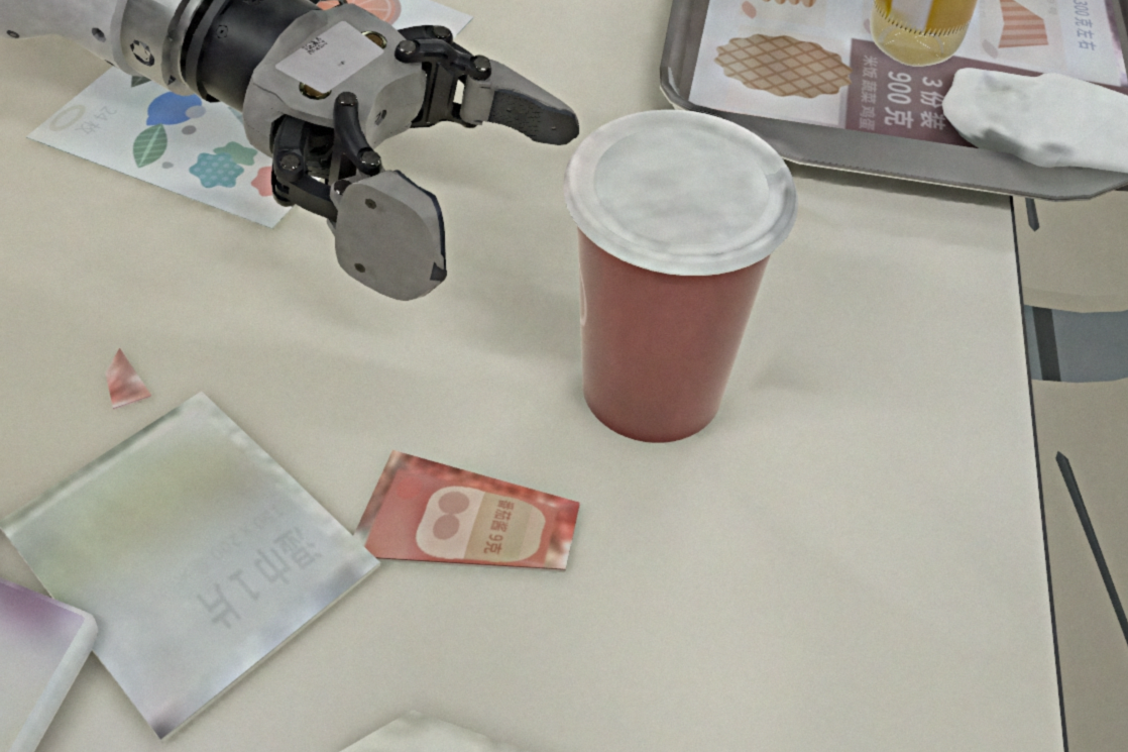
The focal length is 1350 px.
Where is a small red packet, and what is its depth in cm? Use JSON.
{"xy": [422, 524], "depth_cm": 53.6}
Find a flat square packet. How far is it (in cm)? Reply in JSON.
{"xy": [237, 545], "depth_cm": 51.8}
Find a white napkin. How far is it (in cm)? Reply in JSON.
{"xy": [1109, 141], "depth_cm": 70.8}
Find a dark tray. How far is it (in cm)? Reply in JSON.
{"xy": [826, 140], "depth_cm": 71.1}
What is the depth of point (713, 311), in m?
0.520
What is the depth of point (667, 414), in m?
0.567
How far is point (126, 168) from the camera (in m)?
0.675
